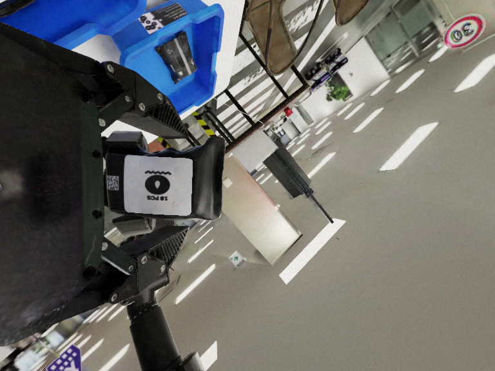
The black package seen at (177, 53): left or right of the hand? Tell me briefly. Left, judging by the image.
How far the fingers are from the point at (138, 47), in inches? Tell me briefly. Roughly 10.8 inches.
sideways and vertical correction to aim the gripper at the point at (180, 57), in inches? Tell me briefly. 5.2 inches to the left and 12.6 inches up, then it's aligned.
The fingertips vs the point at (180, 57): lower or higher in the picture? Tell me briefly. In the picture, the fingertips appear lower than the point at (180, 57).
